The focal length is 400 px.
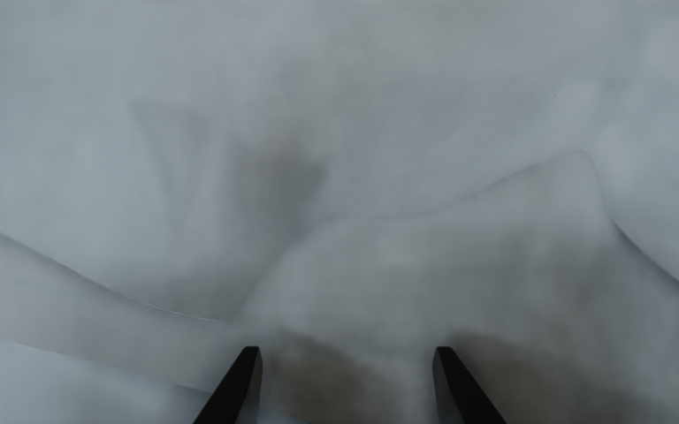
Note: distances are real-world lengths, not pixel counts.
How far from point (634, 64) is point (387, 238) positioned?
0.09m

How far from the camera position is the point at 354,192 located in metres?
0.12

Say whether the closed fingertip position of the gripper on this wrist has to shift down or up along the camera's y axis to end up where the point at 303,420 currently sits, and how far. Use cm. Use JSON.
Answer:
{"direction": "down", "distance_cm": 2.1}

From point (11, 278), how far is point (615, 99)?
19.5 cm

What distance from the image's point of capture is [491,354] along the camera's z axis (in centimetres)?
12.1

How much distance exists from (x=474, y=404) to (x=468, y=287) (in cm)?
3.6

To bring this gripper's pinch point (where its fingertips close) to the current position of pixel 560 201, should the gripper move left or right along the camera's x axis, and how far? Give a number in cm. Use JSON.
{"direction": "right", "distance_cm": 6.7}

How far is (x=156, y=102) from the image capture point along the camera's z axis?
109 millimetres

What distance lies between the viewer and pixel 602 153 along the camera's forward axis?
0.12 m

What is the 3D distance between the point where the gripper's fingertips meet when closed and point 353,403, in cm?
1.7

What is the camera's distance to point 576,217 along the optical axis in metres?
0.12

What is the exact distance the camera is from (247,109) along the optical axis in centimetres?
11.1

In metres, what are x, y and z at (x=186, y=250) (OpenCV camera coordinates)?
(-0.044, 0.011, 0.115)

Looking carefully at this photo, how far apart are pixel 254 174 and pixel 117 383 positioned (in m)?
0.08

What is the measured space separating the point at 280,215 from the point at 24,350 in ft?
0.31

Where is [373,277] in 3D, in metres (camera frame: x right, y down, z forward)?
(0.010, 0.020, 0.122)

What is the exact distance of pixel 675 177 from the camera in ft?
0.38

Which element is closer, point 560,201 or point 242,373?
point 242,373

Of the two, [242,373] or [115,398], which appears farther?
[115,398]

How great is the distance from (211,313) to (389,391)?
0.06 metres

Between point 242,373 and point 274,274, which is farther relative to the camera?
point 274,274

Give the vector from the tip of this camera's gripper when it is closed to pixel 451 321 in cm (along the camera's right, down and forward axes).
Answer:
(3.2, -0.9, 0.6)

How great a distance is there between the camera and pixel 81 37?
11.0 centimetres

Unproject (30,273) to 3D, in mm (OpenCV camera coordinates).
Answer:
(-97, 19, 125)

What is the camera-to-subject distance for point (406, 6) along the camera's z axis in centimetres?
11.7
